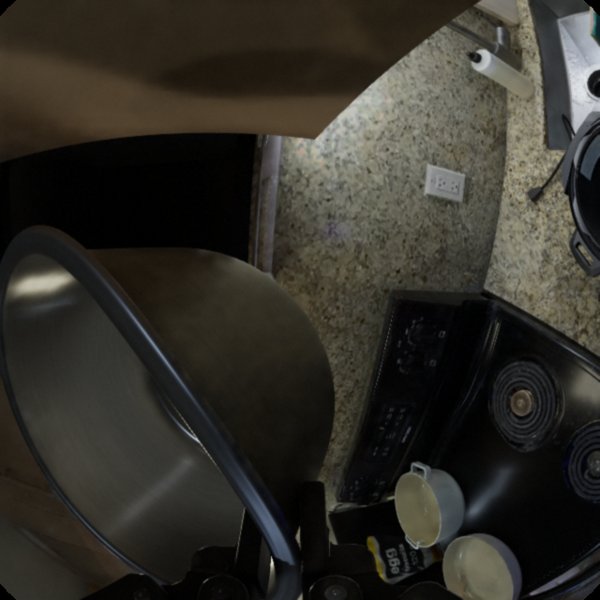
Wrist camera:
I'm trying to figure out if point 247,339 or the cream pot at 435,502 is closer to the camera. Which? Point 247,339 is closer.
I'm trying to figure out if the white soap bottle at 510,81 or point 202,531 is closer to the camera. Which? Point 202,531 is closer.
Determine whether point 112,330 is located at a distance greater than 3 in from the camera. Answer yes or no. Yes
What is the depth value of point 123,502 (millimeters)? Maybe 138 mm.
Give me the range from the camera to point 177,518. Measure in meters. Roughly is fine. The depth is 0.14 m.
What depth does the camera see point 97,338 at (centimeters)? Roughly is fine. Approximately 18 cm.
